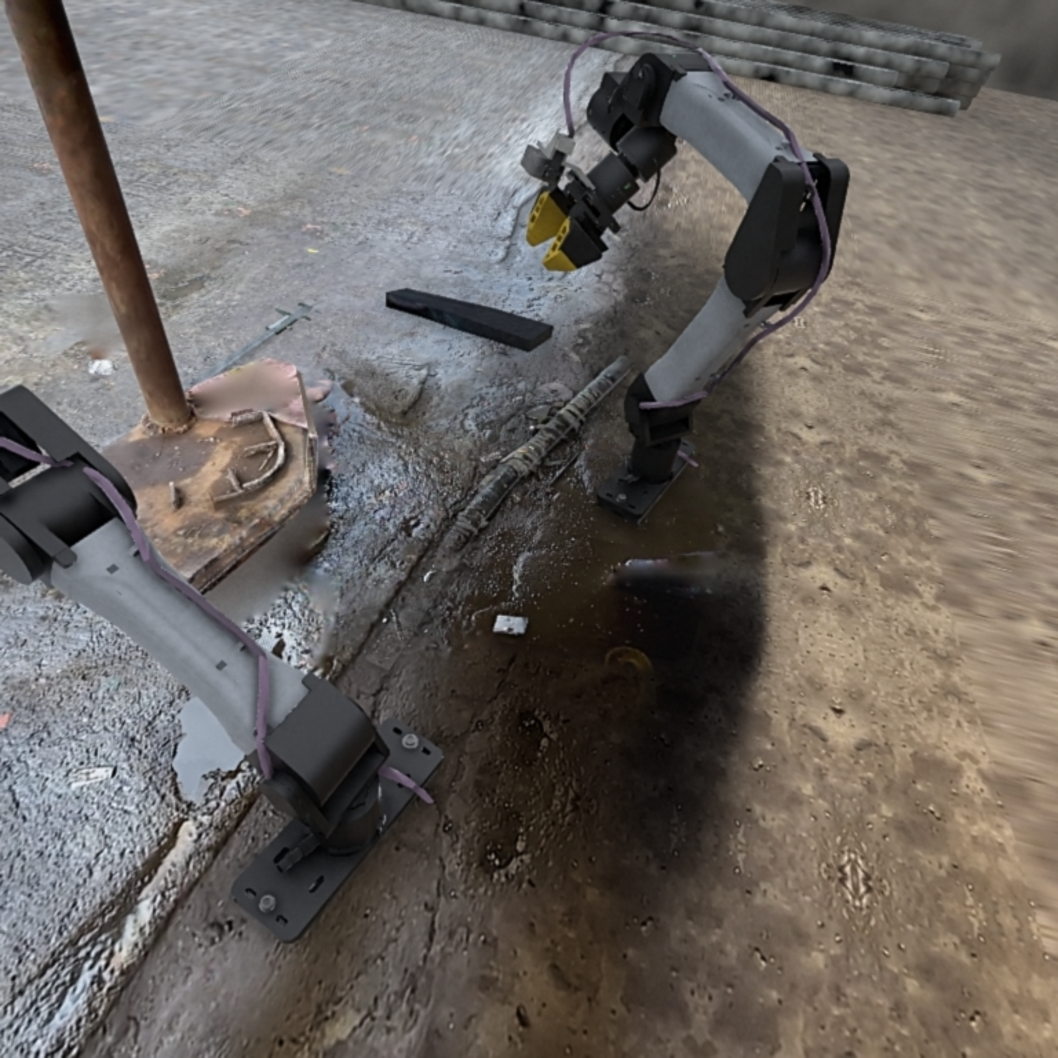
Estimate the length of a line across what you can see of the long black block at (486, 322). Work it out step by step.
Actual size: about 30.4 cm
Edges: (385, 292), (546, 340)
Size in the image = sqrt((546 - 385)^2 + (340 - 292)^2) = 168 px
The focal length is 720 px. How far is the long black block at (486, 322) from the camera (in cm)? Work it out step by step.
Depth = focal length * actual size / size in the image = 720 * 30.4 / 168 = 130.3 cm
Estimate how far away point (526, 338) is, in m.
1.232
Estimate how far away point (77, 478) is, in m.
0.527
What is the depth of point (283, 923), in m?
0.577
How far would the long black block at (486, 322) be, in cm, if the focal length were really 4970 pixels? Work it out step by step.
Depth = focal length * actual size / size in the image = 4970 * 30.4 / 168 = 899.3 cm
